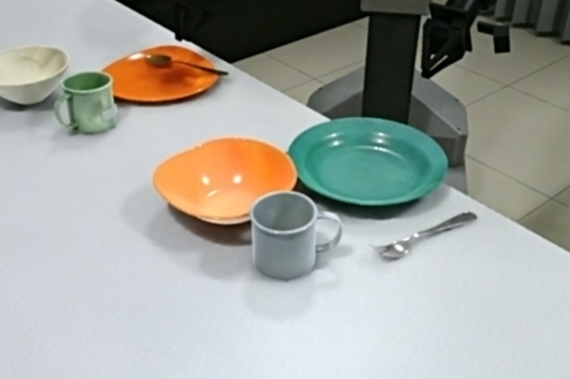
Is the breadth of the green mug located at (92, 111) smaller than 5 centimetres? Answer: no
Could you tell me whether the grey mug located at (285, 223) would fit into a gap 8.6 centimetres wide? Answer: no
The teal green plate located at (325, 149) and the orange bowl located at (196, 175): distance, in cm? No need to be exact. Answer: Around 22 centimetres.
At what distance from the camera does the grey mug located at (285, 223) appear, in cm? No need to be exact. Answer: Looks like 93 centimetres.
